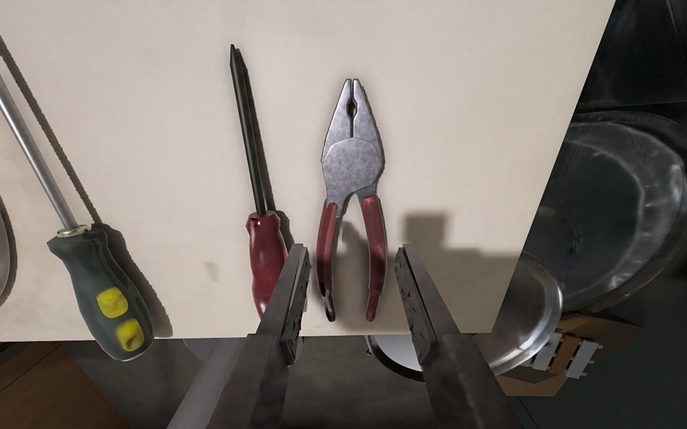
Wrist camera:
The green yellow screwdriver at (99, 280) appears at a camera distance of 0.147 m.
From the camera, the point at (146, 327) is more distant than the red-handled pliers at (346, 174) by 0.049 m.
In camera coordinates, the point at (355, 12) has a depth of 0.103 m.
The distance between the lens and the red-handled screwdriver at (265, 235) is 0.132 m.
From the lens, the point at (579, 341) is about 0.683 m away.
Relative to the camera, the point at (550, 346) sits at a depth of 0.693 m.
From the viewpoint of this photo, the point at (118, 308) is 0.155 m away.
